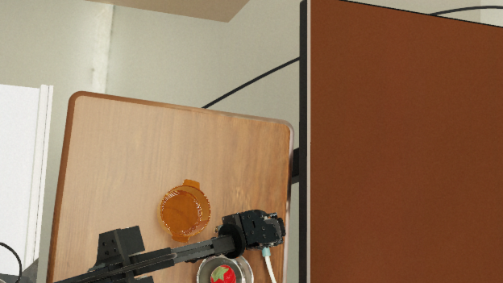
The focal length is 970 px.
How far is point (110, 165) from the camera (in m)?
1.582
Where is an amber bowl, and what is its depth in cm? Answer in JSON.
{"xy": [176, 207], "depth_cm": 160.0}
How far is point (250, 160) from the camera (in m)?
1.658
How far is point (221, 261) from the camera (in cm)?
160.6
